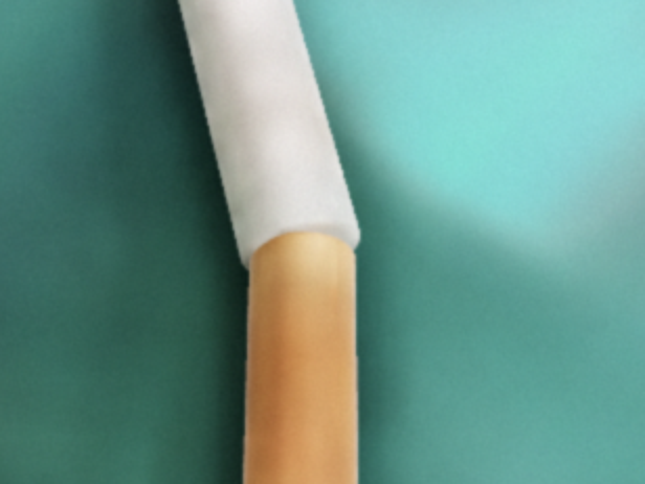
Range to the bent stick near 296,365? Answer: about 0.135 m
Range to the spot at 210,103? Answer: about 0.153 m
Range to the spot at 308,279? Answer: about 0.139 m
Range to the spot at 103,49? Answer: about 0.169 m
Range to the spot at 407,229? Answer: about 0.157 m
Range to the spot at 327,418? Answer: about 0.133 m
